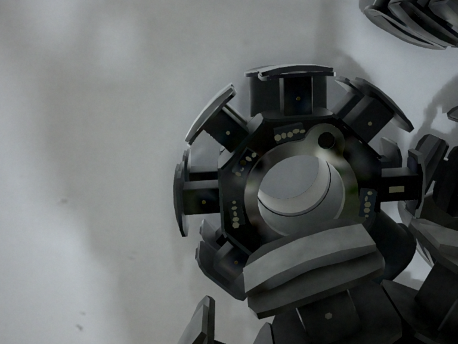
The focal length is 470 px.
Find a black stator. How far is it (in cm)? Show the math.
Pixel: (347, 163)
Opposite edges: (173, 193), (424, 164)
Size in pixels = √((424 - 173)² + (193 - 164)²) = 253 px
True size ≈ 8.4 cm
Depth = focal length · true size / size in pixels = 470 · 8.4 / 253 = 15.6 cm
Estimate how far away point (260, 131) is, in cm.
15.2
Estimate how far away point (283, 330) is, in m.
0.088
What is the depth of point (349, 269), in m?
0.074
